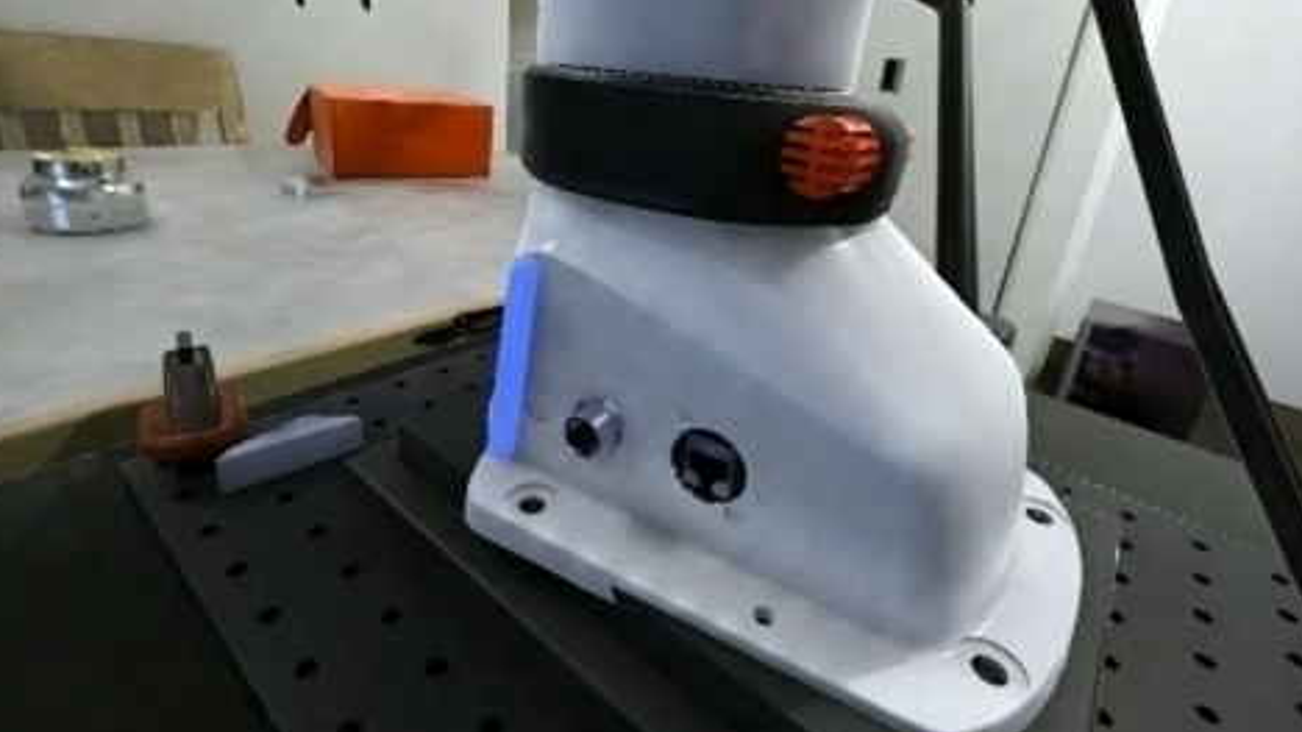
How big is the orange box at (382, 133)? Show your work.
Actual size: about 30.6 cm
Edge pixels: (289, 127), (491, 140)
Size in pixels = sqrt((491 - 289)^2 + (140 - 127)^2) = 202 px
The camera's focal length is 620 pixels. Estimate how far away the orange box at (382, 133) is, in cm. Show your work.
Depth = focal length * actual size / size in pixels = 620 * 30.6 / 202 = 93.9 cm
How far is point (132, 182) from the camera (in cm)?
54.5
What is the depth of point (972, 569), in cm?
16.2
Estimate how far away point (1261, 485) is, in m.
0.09
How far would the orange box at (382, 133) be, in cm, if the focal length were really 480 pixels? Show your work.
Depth = focal length * actual size / size in pixels = 480 * 30.6 / 202 = 72.7 cm
